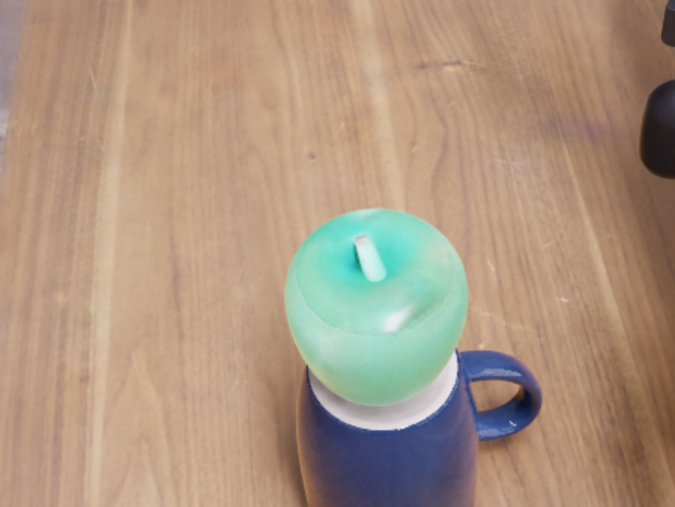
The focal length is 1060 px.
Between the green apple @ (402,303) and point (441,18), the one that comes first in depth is the green apple @ (402,303).
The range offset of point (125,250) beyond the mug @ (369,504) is eighteen centimetres.
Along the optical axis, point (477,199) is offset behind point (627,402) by ten centimetres.
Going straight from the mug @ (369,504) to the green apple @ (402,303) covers twelve centimetres.
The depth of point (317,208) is sixty-four centimetres.
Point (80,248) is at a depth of sixty-four centimetres.
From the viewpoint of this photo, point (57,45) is seventy-six centimetres away.
